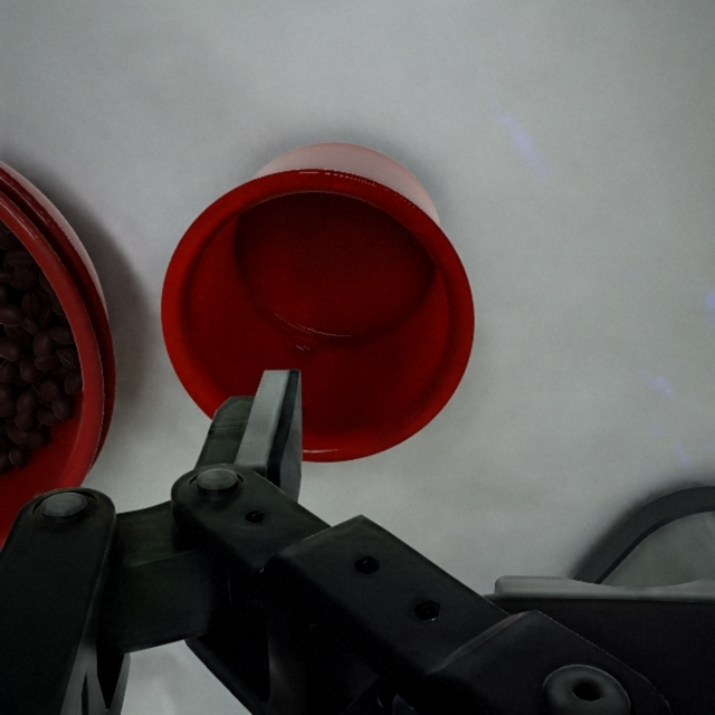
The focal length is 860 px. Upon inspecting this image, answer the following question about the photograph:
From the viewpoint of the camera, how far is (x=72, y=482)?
0.291 meters

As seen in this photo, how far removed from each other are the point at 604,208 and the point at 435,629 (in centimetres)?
26.2

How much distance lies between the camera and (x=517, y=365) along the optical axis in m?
0.343

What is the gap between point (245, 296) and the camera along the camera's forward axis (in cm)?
32.4

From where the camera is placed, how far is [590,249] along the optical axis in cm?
32.2

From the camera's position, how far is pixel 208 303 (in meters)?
0.280

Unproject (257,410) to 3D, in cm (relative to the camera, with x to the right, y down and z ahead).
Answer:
(-1.6, 0.8, 13.4)

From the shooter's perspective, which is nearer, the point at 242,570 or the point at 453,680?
the point at 453,680

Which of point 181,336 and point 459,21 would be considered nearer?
point 181,336

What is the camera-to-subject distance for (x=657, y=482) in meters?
0.362

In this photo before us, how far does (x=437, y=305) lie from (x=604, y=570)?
0.145 metres

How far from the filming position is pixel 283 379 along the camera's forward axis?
147mm

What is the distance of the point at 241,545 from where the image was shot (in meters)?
0.100

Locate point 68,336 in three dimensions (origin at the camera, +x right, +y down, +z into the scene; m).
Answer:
(-0.102, -0.007, 0.302)

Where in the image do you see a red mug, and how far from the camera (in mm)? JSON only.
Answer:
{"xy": [336, 219], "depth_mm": 319}

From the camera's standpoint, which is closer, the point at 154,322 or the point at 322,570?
the point at 322,570

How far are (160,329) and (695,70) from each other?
220 mm

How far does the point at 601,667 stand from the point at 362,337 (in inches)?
10.46
